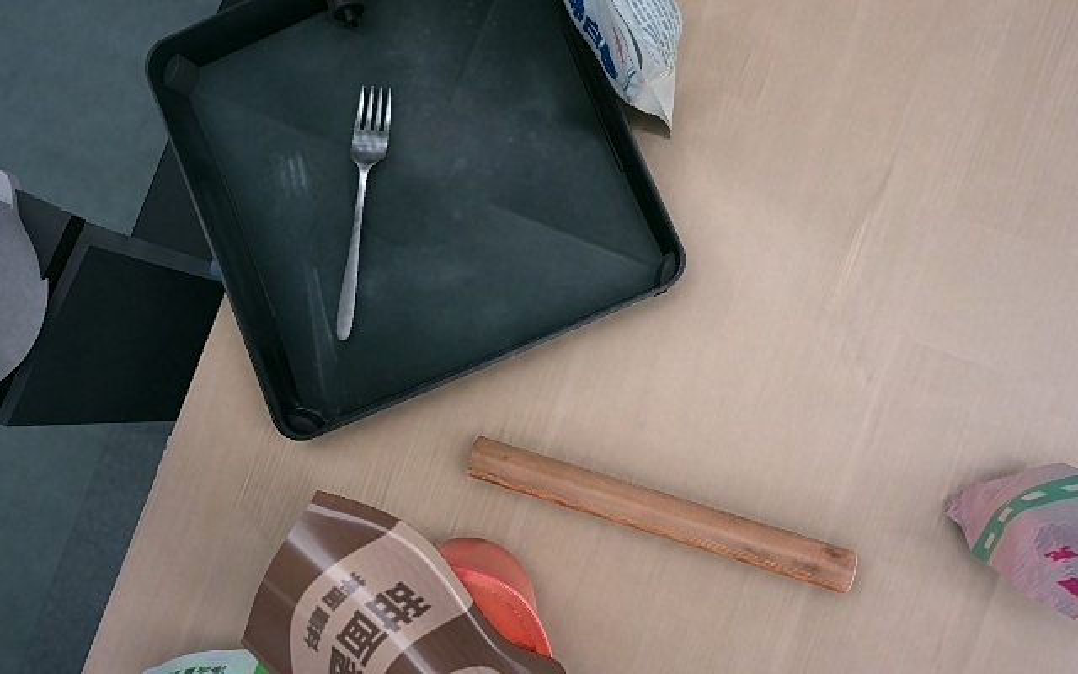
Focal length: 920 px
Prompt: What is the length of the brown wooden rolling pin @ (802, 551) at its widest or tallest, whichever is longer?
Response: 24.1 cm

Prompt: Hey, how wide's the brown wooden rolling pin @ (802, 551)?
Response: 2.6 cm

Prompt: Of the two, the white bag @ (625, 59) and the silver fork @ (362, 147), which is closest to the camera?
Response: the white bag

